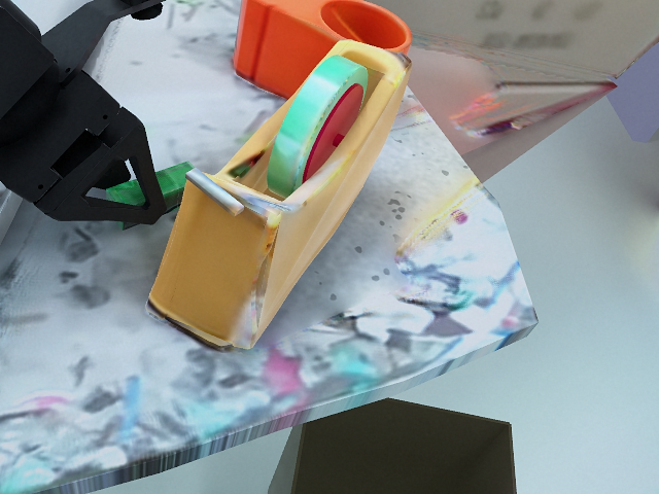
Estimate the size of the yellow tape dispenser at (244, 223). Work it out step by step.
True span ≈ 21.3 cm
Opposite edges: (173, 324), (371, 46)
Span in the image = √((371 − 173)² + (324 − 46)²) = 341 px
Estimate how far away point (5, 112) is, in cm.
28.1
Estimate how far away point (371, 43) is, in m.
0.543
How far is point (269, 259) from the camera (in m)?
0.318
